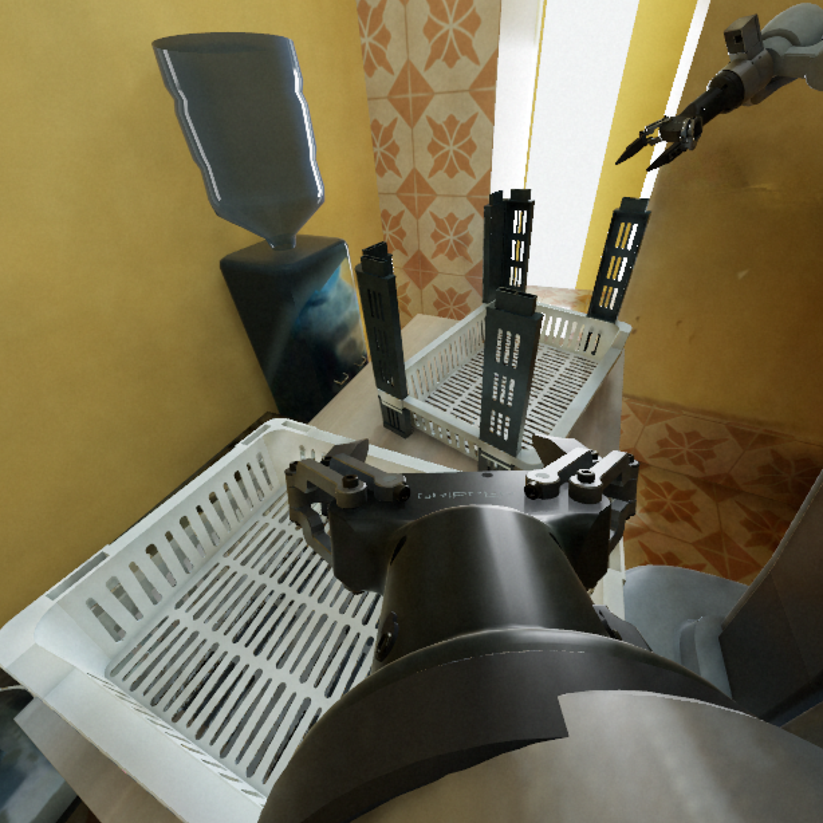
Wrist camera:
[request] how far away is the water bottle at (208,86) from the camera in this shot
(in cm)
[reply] 64.2 cm
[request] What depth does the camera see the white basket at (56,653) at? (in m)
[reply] 0.261 m
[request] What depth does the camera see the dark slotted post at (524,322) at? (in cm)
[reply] 33.8 cm
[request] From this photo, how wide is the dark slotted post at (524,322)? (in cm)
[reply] 5.7 cm
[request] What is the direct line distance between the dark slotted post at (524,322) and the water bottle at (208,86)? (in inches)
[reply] 29.5 in
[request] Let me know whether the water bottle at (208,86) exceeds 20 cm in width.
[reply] Yes
